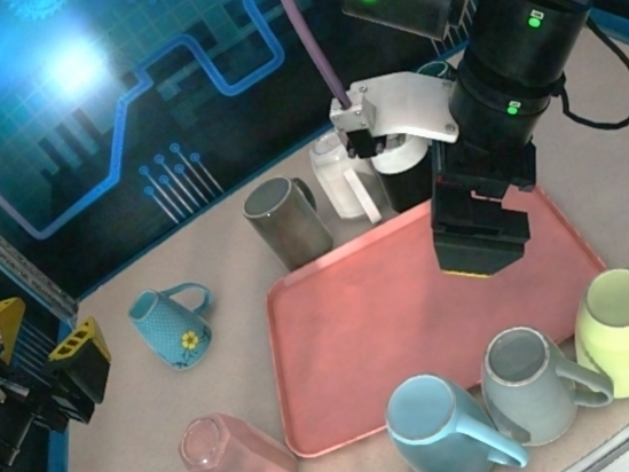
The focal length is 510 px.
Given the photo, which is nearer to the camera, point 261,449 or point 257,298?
point 261,449

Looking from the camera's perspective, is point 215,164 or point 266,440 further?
point 215,164

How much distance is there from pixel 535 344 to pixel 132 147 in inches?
29.97

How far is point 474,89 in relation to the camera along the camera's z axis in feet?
0.87

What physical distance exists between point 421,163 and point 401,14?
1.274 ft

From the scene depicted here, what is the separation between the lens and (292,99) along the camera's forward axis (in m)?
0.91

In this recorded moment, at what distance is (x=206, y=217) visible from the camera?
3.046ft

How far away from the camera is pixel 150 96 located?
0.84m

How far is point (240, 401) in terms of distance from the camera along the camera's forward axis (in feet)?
1.96

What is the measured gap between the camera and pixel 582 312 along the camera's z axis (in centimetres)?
35.4

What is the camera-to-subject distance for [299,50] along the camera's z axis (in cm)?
86.6

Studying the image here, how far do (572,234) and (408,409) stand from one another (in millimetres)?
286

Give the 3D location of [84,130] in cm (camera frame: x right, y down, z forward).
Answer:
(-41.1, -18.8, 83.2)

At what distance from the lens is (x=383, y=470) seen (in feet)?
1.48

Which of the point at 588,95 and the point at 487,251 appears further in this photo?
the point at 588,95

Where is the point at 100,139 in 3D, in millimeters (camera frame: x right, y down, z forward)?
(-385, -173, 851)

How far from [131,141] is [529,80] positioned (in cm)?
77.5
